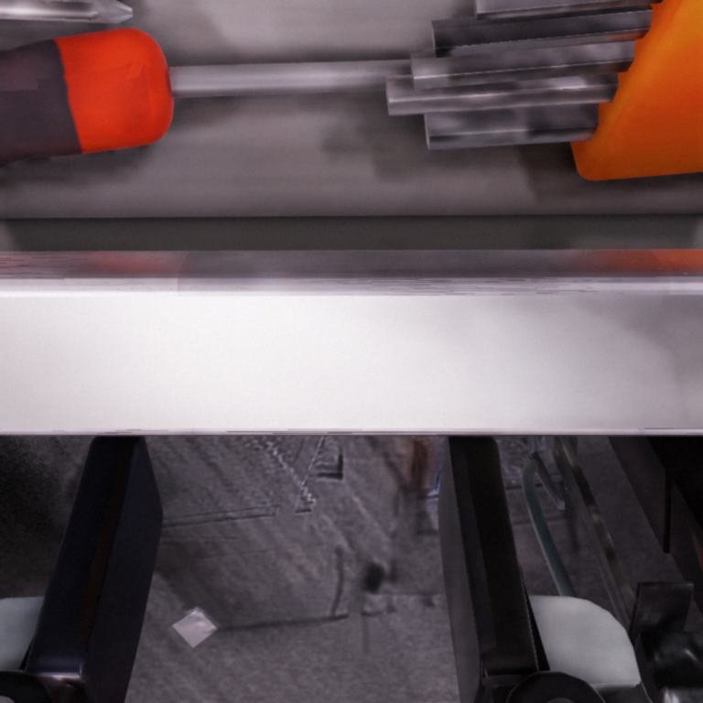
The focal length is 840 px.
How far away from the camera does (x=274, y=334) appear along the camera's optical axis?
0.078 m

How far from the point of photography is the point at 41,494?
110.0cm

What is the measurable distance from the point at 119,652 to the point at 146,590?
1.5 centimetres

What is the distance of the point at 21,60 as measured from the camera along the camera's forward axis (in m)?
0.108

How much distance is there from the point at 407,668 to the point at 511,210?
47.91 inches

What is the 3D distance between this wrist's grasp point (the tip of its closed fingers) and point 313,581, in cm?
108.1

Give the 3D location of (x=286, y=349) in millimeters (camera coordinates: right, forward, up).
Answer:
(-6, 79, 0)

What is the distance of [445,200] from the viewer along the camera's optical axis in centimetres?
13.2

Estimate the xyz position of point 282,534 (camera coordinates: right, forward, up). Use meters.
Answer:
(-0.093, 1.128, -0.246)

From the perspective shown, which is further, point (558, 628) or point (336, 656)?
point (336, 656)

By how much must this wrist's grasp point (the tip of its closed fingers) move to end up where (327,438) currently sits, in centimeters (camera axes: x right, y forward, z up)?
(-2.2, 92.6, -9.4)

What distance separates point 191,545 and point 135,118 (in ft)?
3.565

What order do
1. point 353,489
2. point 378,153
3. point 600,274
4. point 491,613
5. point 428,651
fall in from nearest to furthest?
point 600,274 → point 491,613 → point 378,153 → point 353,489 → point 428,651

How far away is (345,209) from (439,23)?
0.039m

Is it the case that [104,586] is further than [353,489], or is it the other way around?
[353,489]

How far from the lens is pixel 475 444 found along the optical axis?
119 millimetres

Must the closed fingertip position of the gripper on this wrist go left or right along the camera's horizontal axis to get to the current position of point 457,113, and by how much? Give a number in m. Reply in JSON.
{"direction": "right", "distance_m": 0.022}

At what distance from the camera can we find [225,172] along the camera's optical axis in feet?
0.427

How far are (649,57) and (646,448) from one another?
0.500m

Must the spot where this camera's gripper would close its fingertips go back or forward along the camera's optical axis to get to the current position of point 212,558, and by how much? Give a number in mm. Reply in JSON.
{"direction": "forward", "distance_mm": 1018}

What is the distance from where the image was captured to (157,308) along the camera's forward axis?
0.254 feet

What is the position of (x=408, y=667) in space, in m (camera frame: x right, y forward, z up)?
(0.085, 1.242, -0.469)

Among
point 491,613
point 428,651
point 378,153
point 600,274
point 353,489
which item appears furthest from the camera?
point 428,651

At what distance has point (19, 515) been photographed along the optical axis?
3.663ft

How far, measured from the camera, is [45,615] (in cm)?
10.0

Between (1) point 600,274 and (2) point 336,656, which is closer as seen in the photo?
(1) point 600,274

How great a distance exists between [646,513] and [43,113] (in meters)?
0.555
